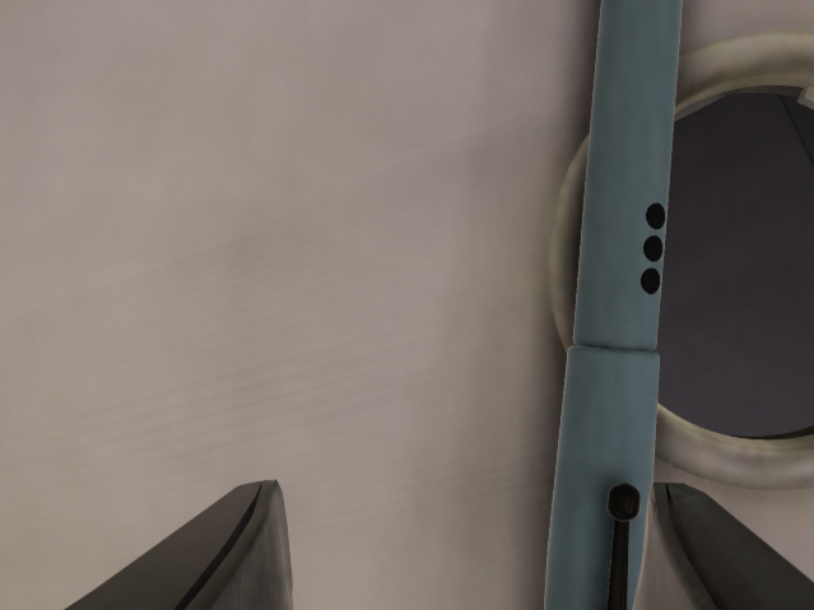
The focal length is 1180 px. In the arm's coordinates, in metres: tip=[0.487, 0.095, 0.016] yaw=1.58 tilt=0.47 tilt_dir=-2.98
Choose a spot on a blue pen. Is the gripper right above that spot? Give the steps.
Blue pen: at (615, 240)
Going straight down, the gripper lands at: (512, 423)
Offset right in the picture ≈ 0.015 m
Offset up in the picture ≈ 0.028 m
Picture right, in the arm's axes = (cos(yaw), sin(yaw)) = (cos(1.58), sin(1.58)) = (-0.009, 1.000)
Picture up, in the arm's axes = (-sin(yaw), cos(yaw)) = (-1.000, -0.009)
Move = offset right × picture right + offset up × picture up = 0.015 × (-0.009, 1.000) + 0.028 × (-1.000, -0.009) = (-0.028, 0.015) m
New position = tip + move = (0.487, 0.095) + (-0.028, 0.015) = (0.459, 0.110) m
Length of the move = √((-0.028)² + 0.015²) = 0.032 m
Lined up (within 0.02 m)? 0.032 ≥ 0.02, so no
